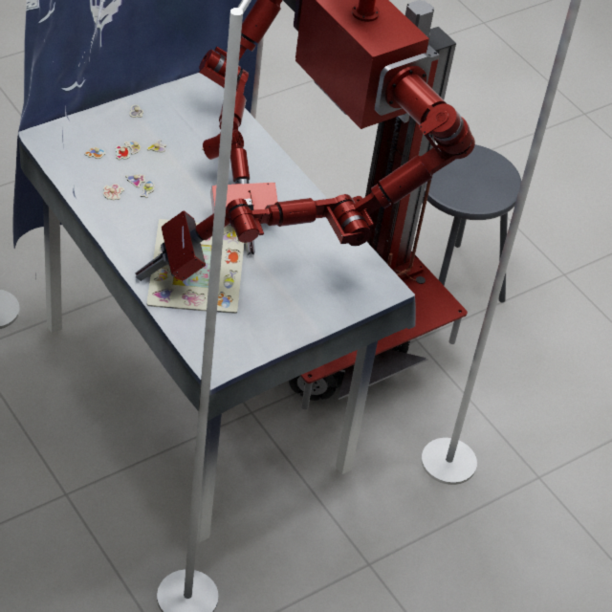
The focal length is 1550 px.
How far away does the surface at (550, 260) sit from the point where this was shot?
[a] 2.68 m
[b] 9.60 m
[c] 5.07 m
c
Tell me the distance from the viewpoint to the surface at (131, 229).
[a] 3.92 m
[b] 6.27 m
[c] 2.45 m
a
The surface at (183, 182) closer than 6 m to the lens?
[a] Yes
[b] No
a
